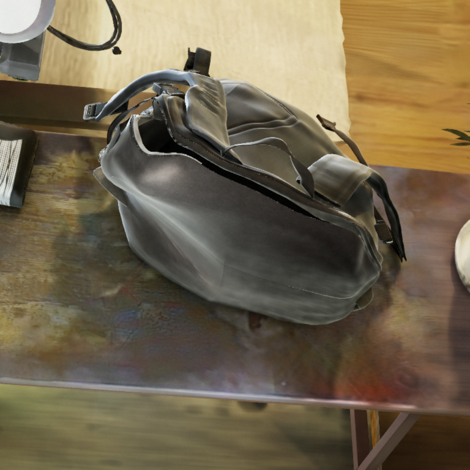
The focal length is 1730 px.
The backpack less wide than 0.15 m?
No.

